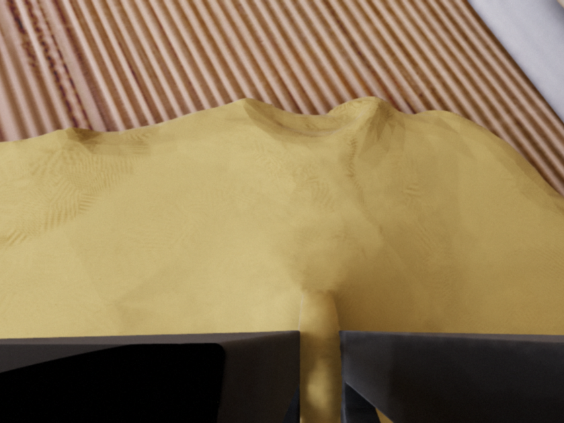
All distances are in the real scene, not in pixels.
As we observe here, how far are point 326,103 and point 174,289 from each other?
4.60 inches

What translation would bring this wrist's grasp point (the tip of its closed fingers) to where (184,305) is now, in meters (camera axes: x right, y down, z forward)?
(-0.038, -0.008, 0.020)

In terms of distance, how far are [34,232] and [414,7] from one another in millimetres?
205

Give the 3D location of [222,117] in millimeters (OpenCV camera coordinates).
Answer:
(-21, -34, 129)

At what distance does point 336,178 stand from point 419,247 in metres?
0.03

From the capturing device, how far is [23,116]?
181mm

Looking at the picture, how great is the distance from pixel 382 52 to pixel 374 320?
14.3 cm

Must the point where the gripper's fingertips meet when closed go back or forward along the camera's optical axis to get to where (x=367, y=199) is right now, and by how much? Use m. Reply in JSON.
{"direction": "forward", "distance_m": 0.027}

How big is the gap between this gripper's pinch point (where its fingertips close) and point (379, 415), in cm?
2.4

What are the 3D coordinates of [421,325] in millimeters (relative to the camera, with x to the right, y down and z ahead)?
(41, 34, 101)

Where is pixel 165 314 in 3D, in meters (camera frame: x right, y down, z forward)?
(-0.034, 0.030, 0.105)

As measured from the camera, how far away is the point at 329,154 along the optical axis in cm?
11.6

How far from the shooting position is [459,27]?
185 millimetres

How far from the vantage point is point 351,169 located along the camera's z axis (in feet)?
0.38

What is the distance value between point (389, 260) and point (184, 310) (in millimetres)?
62

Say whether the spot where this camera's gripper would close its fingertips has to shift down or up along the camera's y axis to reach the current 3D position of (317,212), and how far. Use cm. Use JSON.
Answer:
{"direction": "up", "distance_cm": 3.6}

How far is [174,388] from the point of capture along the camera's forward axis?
4.2 cm

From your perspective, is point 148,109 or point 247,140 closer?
point 247,140

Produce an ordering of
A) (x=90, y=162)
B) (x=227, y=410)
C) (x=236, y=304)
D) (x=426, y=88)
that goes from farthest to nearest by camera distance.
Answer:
(x=426, y=88) > (x=90, y=162) > (x=236, y=304) > (x=227, y=410)

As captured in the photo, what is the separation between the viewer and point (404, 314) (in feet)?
0.33

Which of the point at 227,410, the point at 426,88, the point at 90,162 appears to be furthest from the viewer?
the point at 426,88

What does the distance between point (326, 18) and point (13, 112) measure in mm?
165

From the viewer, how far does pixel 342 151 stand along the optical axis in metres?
0.12

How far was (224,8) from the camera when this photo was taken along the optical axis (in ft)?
0.64

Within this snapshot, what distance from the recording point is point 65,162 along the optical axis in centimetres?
12.4

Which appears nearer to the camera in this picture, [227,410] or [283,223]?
[227,410]

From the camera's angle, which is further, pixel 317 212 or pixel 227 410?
pixel 317 212
